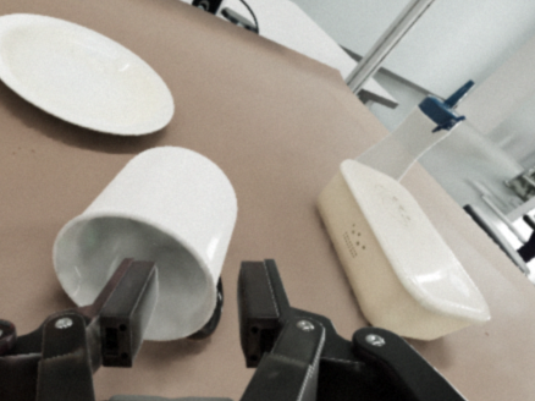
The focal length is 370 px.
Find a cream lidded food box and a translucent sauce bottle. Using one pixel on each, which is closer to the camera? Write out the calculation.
Cream lidded food box: pixel (367, 284), depth ~ 35.9 cm
Translucent sauce bottle: pixel (389, 153), depth ~ 52.3 cm
Comparison: 35.9 < 52.3
Closer: cream lidded food box
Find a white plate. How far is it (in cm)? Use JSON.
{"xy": [82, 72], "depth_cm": 38.8}
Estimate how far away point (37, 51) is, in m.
0.372
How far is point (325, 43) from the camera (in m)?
1.424
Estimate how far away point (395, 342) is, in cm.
10.4
